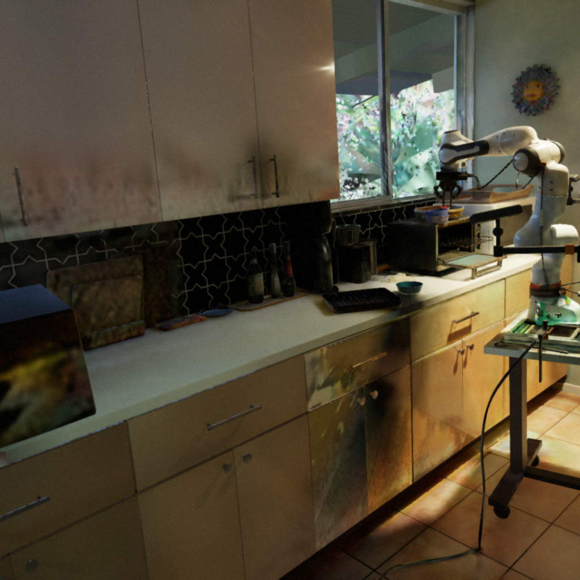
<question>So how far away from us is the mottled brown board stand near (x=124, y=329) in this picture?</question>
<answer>Approx. 2.03 metres</answer>
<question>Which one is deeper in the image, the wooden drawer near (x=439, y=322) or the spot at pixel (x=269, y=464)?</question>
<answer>The wooden drawer near (x=439, y=322)</answer>
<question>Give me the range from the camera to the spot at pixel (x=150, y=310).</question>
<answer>Approx. 2.17 metres</answer>
